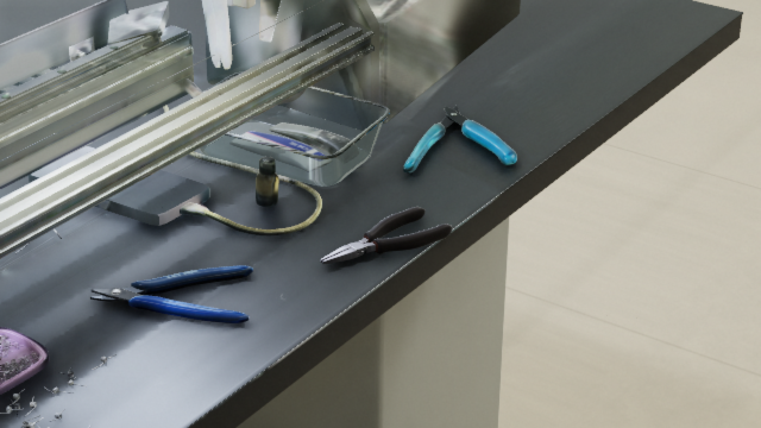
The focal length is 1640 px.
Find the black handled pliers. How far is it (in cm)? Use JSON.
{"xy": [421, 238], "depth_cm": 137.0}
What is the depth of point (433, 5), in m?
1.611
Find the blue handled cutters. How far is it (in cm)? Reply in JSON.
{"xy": [194, 310], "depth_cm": 126.9}
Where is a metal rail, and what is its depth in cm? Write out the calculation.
Location: (52, 106)
Edge pixels: (78, 58), (99, 99)
Span in pixels = sqrt((99 - 78)^2 + (99 - 58)^2) = 46 px
True span ≈ 3.9 cm
Distance = focal length * true span / span in pixels = 1640 * 3.9 / 46 = 139.0 cm
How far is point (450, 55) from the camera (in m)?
1.677
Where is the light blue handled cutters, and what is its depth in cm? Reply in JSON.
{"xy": [471, 128], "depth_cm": 155.6}
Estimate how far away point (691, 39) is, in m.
1.780
